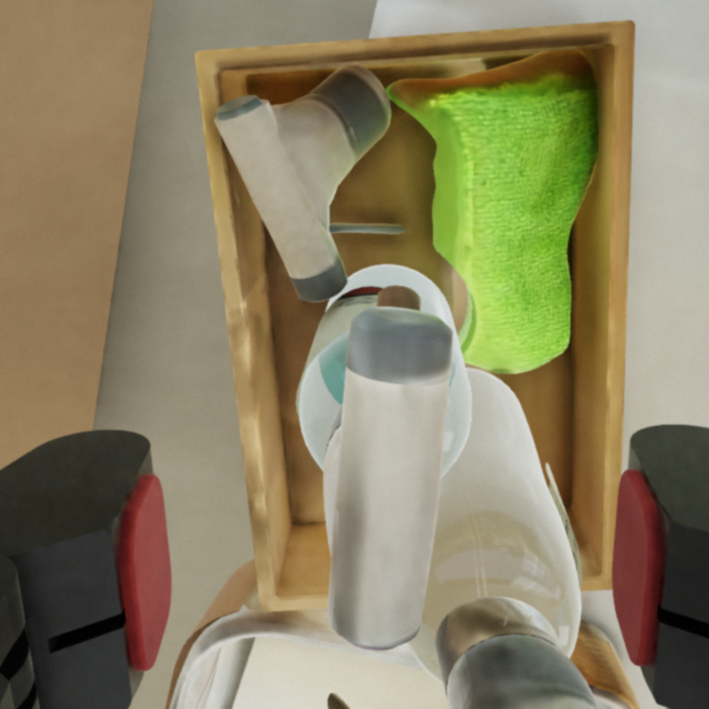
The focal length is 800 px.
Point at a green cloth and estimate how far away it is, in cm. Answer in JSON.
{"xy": [508, 148], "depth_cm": 29.3}
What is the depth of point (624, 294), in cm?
30.5
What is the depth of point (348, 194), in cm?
35.5
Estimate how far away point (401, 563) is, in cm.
17.9
